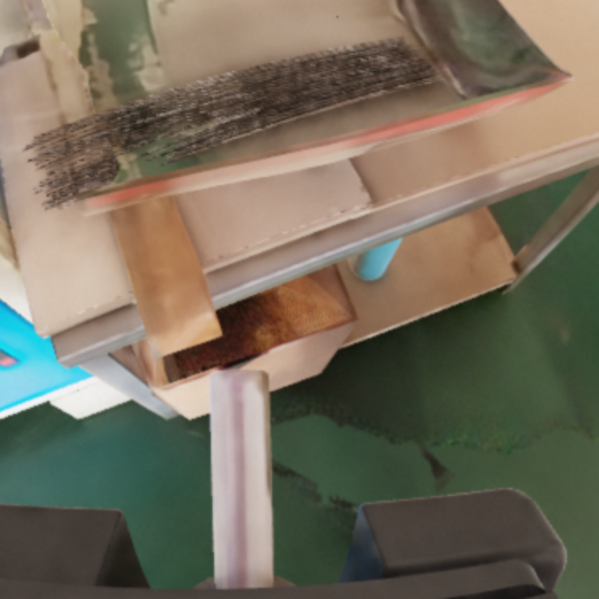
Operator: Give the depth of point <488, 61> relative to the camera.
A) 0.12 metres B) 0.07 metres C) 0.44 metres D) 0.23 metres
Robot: C)
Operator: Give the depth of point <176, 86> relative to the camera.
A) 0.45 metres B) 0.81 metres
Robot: A)
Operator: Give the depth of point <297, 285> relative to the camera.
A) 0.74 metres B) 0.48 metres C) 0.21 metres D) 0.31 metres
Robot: A)
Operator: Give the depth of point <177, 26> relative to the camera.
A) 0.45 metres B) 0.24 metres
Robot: A)
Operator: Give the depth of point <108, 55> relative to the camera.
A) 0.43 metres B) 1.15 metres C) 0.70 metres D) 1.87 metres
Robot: A)
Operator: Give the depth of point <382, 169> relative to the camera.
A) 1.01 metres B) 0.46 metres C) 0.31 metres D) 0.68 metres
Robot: B)
